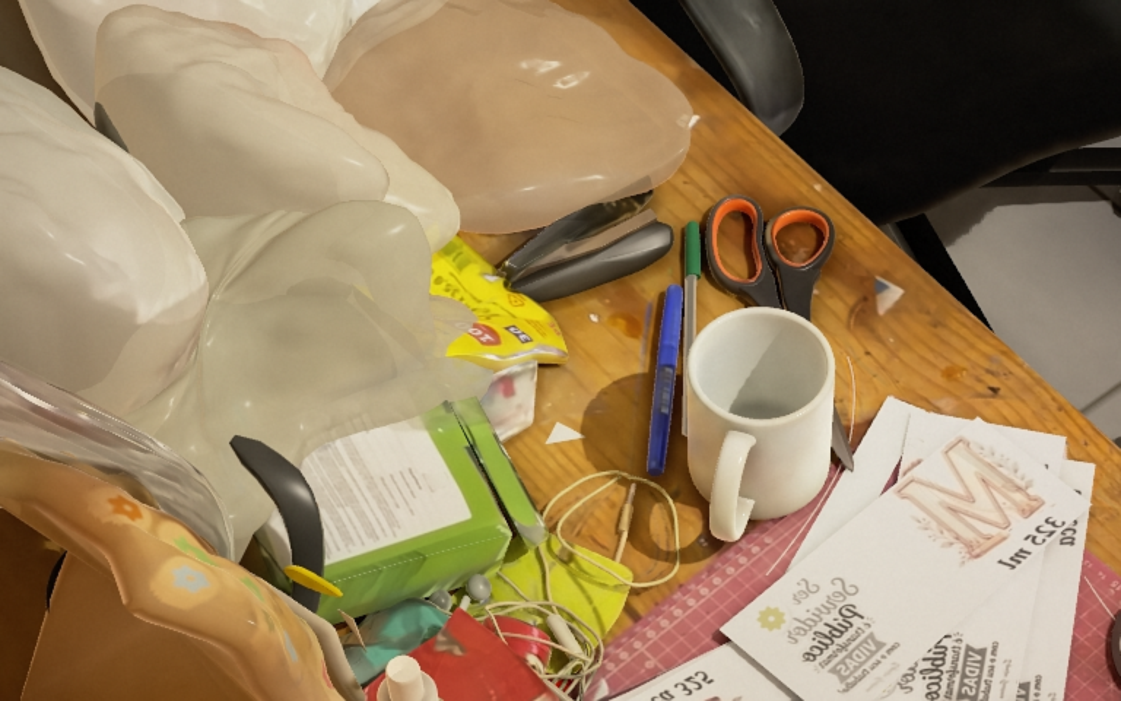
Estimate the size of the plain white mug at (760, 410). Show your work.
Physical span ≈ 12.4 cm
Edges: (760, 306), (760, 519)
Span in pixels = 519 - 306 = 213 px
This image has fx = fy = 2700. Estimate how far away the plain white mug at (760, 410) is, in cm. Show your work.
Depth = focal length * physical span / span in pixels = 2700 * 12.4 / 213 = 157.2 cm
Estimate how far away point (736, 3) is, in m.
1.954
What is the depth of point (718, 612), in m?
1.524
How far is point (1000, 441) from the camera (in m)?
1.577
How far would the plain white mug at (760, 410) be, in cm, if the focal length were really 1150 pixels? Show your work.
Depth = focal length * physical span / span in pixels = 1150 * 12.4 / 213 = 66.9 cm
